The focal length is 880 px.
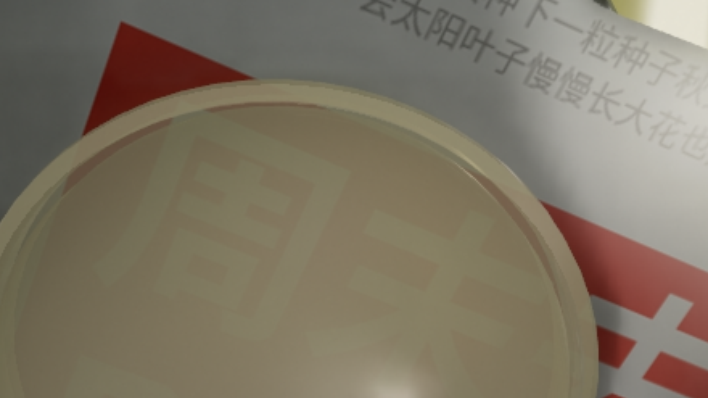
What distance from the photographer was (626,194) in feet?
0.258

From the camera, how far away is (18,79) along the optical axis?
0.074 metres

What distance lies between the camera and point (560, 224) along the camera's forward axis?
3.14 inches

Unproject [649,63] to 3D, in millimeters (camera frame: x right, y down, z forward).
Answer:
(24, -11, 75)

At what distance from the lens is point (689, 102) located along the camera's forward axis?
76 mm

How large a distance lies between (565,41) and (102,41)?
38 mm

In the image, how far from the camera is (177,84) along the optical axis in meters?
0.074

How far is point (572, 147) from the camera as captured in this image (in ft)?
0.253

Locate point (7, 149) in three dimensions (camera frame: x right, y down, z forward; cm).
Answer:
(-3.0, -0.4, 7.6)

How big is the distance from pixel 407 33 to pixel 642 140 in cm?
2.2

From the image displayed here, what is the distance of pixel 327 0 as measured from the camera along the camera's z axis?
72 mm

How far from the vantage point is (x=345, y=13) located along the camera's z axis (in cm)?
7.2

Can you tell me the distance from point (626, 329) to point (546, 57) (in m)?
0.028

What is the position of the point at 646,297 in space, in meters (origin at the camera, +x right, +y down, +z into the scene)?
(0.027, 0.009, 0.083)

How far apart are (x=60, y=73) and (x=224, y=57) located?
0.014 meters

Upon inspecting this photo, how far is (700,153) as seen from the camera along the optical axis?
0.078 meters

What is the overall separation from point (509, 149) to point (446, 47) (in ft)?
0.035

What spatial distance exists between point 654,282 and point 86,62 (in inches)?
2.13
